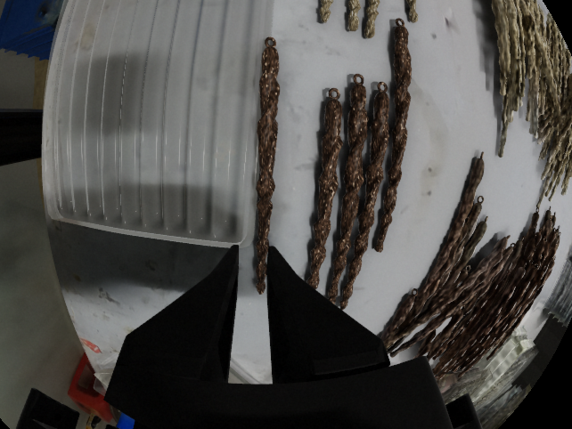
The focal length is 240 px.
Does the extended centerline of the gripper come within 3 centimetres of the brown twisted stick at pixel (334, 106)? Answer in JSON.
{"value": false}
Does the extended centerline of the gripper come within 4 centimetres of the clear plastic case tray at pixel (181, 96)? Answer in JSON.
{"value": false}
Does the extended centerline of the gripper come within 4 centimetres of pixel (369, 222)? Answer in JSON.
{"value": false}
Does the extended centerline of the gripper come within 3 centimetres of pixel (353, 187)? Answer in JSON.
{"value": false}
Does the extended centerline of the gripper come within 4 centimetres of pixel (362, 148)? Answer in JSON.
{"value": false}
